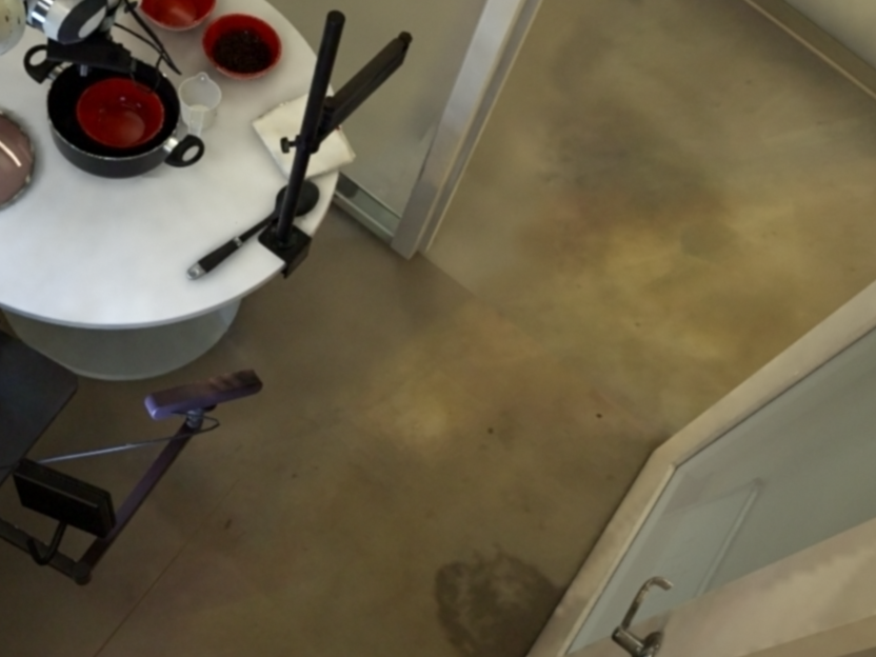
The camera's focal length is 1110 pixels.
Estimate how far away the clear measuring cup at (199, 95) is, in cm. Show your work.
Actual span ≈ 10.9 cm
Edge pixels: (197, 74), (204, 128)
Apparent span = √((204 − 197)² + (128 − 74)²) = 54 px
Depth = focal length × actual span ÷ apparent span = 1110 × 10.9 ÷ 54 = 224.1 cm
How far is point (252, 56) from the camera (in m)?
2.40
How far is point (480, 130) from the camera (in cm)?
261.5
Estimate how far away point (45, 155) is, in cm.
217.2
